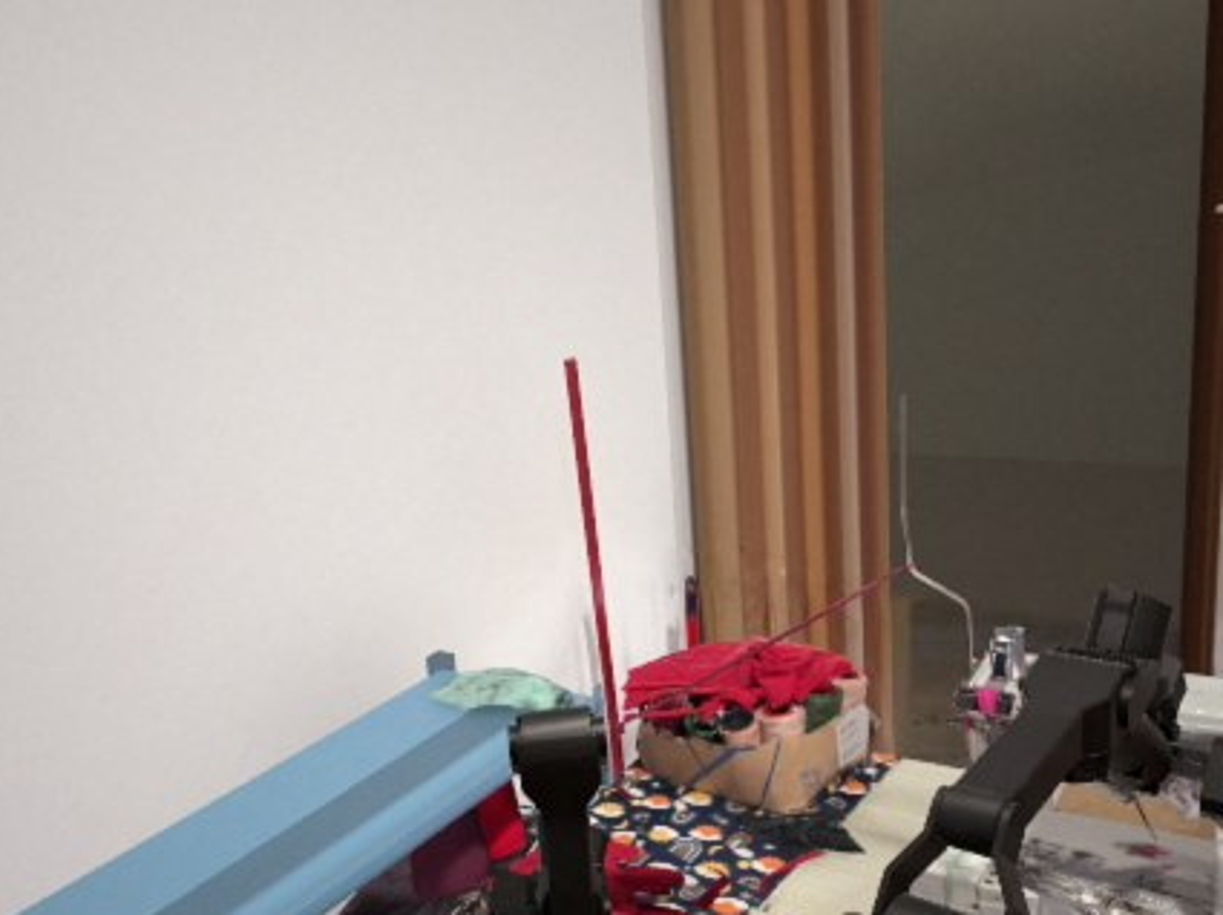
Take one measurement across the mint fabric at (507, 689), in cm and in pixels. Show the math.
True size ≈ 19.1 cm
Edge pixels: (438, 689), (566, 689)
Size in pixels = 566 - 438 = 128 px
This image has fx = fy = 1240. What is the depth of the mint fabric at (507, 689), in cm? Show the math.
Depth = focal length · true size / size in pixels = 1240 · 19.1 / 128 = 185.0 cm
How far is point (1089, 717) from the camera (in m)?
0.860
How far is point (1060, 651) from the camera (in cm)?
96.3
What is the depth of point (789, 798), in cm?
164.8
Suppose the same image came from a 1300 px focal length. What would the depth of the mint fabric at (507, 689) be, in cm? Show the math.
Depth = focal length · true size / size in pixels = 1300 · 19.1 / 128 = 194.0 cm
